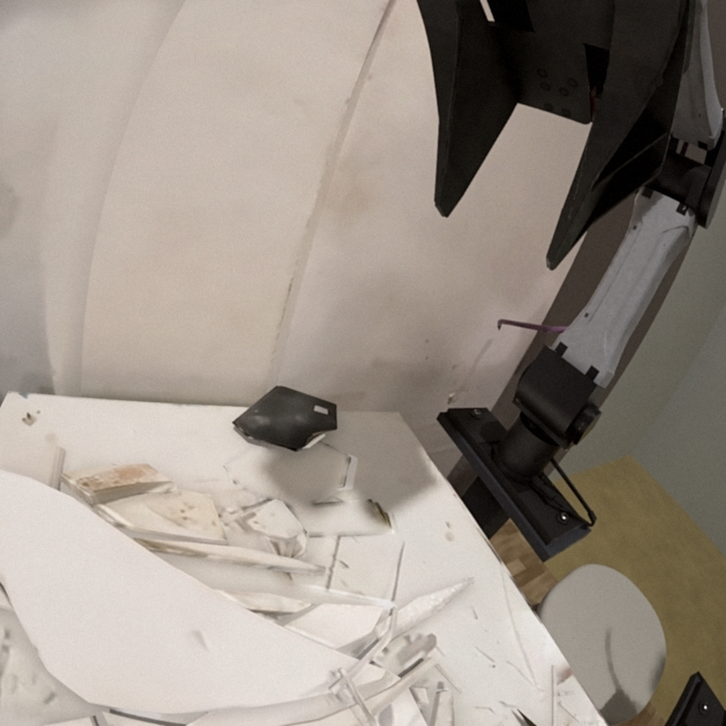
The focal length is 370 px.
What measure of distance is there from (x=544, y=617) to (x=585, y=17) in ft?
1.91

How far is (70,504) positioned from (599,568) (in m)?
0.71

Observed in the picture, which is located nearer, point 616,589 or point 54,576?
point 54,576

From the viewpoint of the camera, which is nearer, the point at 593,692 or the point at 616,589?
the point at 593,692

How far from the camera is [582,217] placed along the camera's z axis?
11.2cm

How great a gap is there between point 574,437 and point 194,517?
335 mm

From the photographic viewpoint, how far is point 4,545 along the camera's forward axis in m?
0.13

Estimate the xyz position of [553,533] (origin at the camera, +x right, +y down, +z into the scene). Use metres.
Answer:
(0.190, 0.171, 0.307)

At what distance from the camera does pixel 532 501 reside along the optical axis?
0.34 metres

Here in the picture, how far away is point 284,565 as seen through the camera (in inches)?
8.61

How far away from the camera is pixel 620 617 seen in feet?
1.25

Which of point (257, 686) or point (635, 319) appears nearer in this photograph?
point (257, 686)

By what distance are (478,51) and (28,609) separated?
13.68 inches

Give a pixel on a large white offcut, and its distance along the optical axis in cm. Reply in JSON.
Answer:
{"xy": [80, 601], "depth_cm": 13.0}

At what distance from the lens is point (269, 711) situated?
0.13 metres

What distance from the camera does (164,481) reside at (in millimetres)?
227

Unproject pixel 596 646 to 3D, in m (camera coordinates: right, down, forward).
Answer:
(0.329, 0.400, 0.335)

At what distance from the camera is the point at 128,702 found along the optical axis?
99 millimetres
